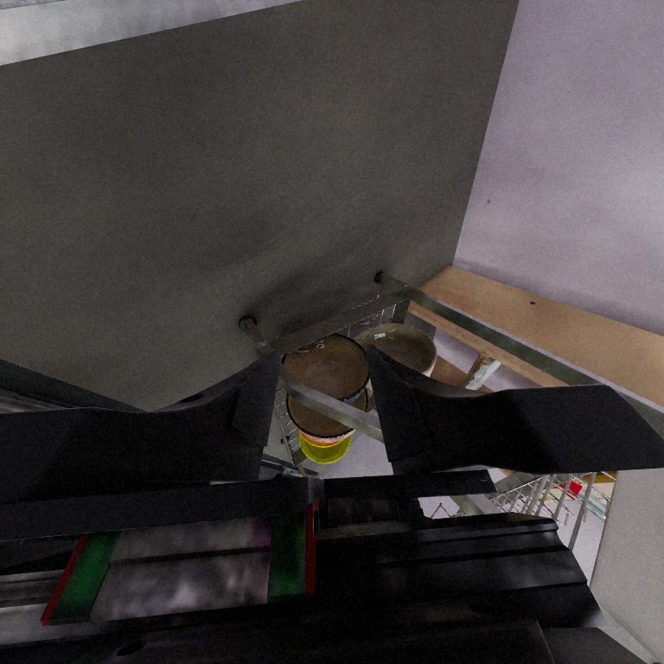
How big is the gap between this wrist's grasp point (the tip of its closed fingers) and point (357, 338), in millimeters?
249

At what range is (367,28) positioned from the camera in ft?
0.625

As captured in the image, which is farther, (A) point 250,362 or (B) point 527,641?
(A) point 250,362

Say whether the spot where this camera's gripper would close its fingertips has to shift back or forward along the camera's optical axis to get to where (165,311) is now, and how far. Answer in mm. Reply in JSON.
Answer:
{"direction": "forward", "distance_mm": 71}

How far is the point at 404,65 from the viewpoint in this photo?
22.6 cm

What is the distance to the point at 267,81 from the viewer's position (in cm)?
17.1

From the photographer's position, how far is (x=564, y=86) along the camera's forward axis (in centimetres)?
28.0

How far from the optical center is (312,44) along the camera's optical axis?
17.5 cm

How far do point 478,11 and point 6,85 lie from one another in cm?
46.5

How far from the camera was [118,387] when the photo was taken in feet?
0.745

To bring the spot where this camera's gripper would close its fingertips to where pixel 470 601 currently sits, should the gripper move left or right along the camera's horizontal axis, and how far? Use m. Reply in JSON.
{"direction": "right", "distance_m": 0.027}

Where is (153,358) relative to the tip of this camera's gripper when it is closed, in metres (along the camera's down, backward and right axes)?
(0.023, -0.089, -0.201)

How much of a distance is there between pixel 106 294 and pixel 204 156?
0.152 metres

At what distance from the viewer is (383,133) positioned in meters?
0.253

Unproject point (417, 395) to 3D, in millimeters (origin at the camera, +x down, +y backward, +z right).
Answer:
(23, -72, 31)

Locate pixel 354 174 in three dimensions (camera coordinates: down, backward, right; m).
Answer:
(-0.207, -0.259, 0.030)

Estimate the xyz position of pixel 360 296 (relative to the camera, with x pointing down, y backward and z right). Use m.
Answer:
(-0.071, -0.397, 0.057)

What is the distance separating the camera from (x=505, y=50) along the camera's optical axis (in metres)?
0.295

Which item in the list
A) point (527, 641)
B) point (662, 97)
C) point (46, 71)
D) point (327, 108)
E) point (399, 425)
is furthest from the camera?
point (662, 97)

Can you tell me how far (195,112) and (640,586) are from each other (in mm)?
425

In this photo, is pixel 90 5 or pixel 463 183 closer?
pixel 90 5

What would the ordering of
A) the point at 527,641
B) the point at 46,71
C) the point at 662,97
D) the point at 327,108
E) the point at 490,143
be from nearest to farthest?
1. the point at 527,641
2. the point at 46,71
3. the point at 327,108
4. the point at 662,97
5. the point at 490,143

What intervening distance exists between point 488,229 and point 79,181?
2.104 feet

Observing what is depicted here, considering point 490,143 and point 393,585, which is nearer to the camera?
point 393,585

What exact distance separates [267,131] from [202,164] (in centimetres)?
6.9

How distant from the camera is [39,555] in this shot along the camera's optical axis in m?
0.143

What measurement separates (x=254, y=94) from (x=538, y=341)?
0.527m
